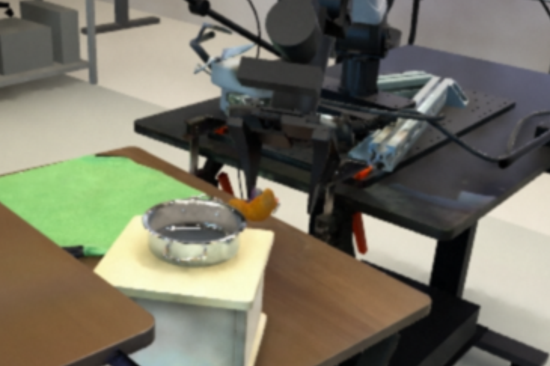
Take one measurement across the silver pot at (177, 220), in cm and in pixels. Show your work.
Actual span ≈ 9.5 cm
Opposite edges: (147, 241), (246, 223)
Span in the image = √((246 − 147)² + (241 − 223)²) = 101 px
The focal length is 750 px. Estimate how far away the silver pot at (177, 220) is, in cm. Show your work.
Distance = focal length × actual span ÷ span in the image = 750 × 9.5 ÷ 101 = 70.5 cm
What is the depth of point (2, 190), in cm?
107.0
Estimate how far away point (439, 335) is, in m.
1.762
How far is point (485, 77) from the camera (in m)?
1.739
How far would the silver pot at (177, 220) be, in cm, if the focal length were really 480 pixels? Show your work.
Distance = focal length × actual span ÷ span in the image = 480 × 9.5 ÷ 101 = 45.1 cm
